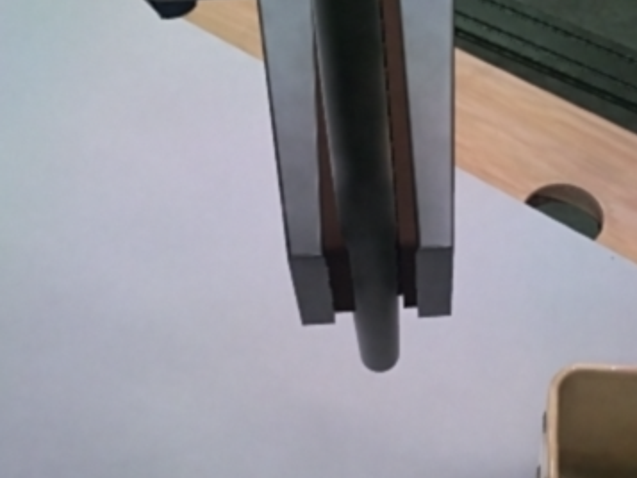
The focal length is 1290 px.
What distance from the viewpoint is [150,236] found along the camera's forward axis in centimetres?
80.8

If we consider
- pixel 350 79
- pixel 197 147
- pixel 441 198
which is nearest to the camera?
pixel 350 79

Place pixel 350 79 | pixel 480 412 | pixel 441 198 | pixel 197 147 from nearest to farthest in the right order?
pixel 350 79 < pixel 441 198 < pixel 480 412 < pixel 197 147

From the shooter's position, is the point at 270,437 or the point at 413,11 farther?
the point at 270,437

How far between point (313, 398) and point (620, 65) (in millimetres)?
1122

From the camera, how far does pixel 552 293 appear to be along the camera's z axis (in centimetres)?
76.4

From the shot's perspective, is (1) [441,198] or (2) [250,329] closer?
(1) [441,198]

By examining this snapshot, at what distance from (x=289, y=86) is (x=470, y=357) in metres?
0.588

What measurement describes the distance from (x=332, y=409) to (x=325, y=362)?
0.099ft

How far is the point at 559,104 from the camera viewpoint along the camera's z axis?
2.858 feet

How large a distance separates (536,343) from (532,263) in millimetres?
56

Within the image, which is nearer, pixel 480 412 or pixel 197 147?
pixel 480 412

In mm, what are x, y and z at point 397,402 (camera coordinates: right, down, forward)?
(44, 92, 731)

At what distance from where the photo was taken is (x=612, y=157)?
0.843 meters

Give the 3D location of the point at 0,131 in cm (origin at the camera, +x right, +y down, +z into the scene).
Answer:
(-21.0, -7.2, 86.4)

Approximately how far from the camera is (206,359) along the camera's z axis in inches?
29.74

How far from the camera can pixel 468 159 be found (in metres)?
0.850

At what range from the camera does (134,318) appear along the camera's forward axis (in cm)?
77.5

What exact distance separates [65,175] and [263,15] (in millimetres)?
683

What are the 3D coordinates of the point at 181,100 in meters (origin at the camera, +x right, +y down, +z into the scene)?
(-0.092, -0.093, 0.869)

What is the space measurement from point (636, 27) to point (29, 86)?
1.128 meters

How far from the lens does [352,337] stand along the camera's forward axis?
2.482 ft

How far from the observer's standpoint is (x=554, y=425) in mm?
596
